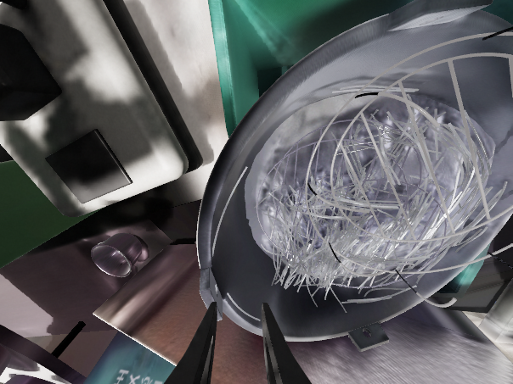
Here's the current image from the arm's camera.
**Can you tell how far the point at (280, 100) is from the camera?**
0.118 m

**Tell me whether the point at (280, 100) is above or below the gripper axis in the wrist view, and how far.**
0.133 m up

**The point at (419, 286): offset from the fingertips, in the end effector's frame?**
0.294 m right, 0.134 m down, 0.129 m forward

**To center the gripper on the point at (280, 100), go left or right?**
right

